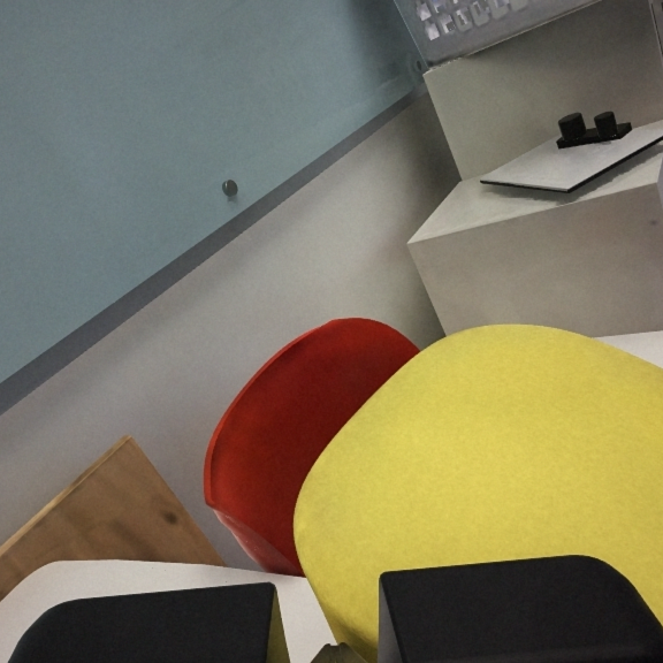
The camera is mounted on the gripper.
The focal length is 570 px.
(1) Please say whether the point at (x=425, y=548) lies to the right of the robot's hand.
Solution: yes
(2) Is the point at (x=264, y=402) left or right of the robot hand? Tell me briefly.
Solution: Confirmed: left.
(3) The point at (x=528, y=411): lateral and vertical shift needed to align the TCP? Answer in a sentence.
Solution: Slide 0.061 m to the right and 0.044 m up.
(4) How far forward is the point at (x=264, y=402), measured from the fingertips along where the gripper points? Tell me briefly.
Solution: Around 0.392 m to go.
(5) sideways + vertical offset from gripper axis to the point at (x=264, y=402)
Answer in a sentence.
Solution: In the gripper frame, pointing the fingers straight at the point at (x=264, y=402) calls for a shift of 0.042 m to the left and 0.136 m down.
